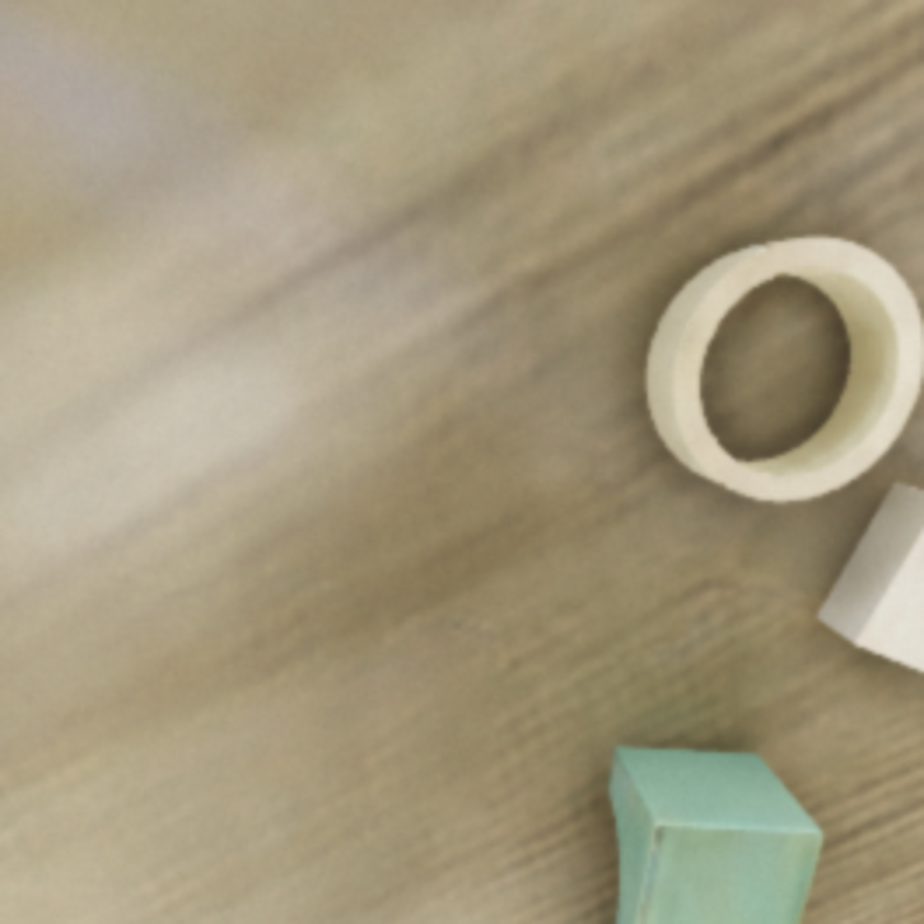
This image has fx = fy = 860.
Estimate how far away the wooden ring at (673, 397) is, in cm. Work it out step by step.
Physical size ≈ 4.2 cm
Edge pixels: (648, 369), (923, 369)
Size in pixels = 923 - 648 = 275 px
Distance = focal length × physical size / size in pixels = 860 × 4.2 / 275 = 13.1 cm
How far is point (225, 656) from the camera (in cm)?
16.2
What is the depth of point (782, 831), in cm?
14.6
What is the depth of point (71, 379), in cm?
14.6
